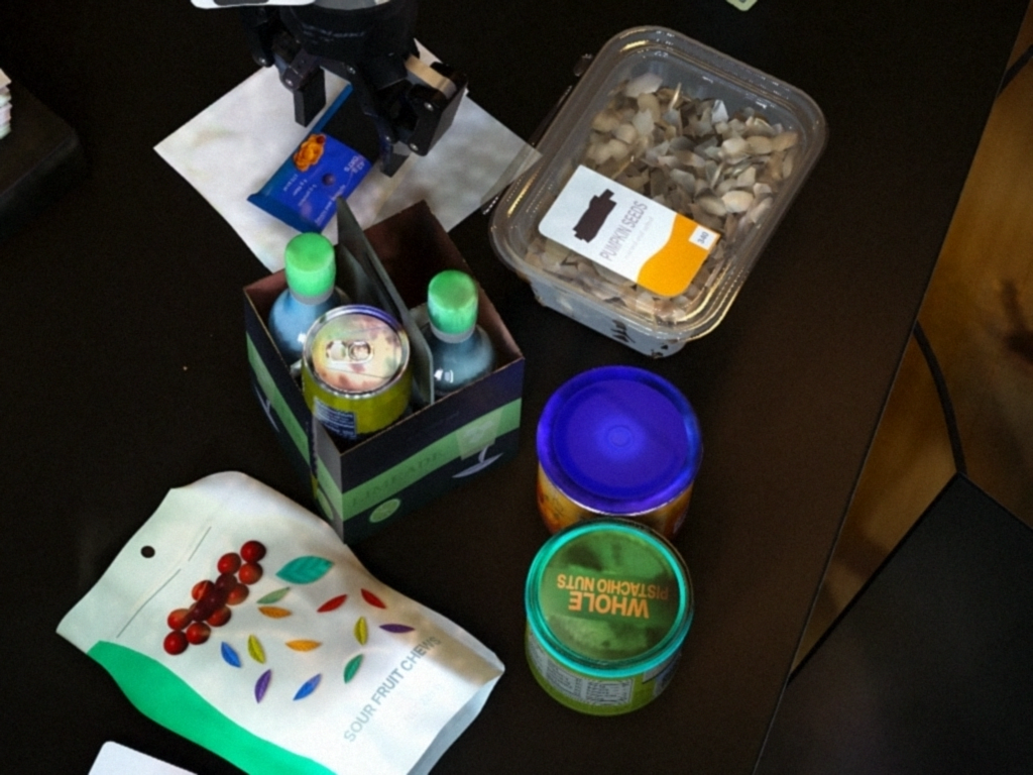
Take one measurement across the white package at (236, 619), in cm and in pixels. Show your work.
Real span ≈ 20.7 cm
Endpoints: (131, 538), (430, 769)
Span in pixels = sqrt((430 - 131)^2 + (769 - 538)^2) = 378 px
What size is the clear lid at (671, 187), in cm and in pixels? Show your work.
Real span ≈ 14.0 cm
Endpoints: (556, 117), (763, 243)
Span in pixels = sqrt((763 - 556)^2 + (243 - 117)^2) = 242 px
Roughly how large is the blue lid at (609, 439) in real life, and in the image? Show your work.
Real span ≈ 8.8 cm
Endpoints: (536, 439), (703, 439)
Span in pixels = 703 - 536 = 167 px
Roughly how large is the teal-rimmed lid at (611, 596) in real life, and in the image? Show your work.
Real span ≈ 8.7 cm
Endpoints: (525, 596), (693, 596)
Span in pixels = 693 - 525 = 168 px
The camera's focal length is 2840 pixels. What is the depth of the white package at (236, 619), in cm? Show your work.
Depth = focal length * real span / span in pixels = 2840 * 20.7 / 378 = 155.5 cm
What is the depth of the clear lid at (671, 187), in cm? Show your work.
Depth = focal length * real span / span in pixels = 2840 * 14.0 / 242 = 164.3 cm
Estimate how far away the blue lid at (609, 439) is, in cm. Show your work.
Depth = focal length * real span / span in pixels = 2840 * 8.8 / 167 = 149.7 cm
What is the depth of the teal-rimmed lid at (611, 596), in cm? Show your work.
Depth = focal length * real span / span in pixels = 2840 * 8.7 / 168 = 147.1 cm
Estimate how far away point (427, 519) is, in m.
1.551
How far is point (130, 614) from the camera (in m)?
1.505
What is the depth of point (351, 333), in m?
1.438
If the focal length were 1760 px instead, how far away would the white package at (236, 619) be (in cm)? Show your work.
Depth = focal length * real span / span in pixels = 1760 * 20.7 / 378 = 96.4 cm
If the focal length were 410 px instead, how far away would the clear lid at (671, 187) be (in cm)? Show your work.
Depth = focal length * real span / span in pixels = 410 * 14.0 / 242 = 23.7 cm
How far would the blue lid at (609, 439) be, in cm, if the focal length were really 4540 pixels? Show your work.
Depth = focal length * real span / span in pixels = 4540 * 8.8 / 167 = 239.2 cm
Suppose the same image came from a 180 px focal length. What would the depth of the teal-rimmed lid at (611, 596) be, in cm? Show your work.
Depth = focal length * real span / span in pixels = 180 * 8.7 / 168 = 9.3 cm
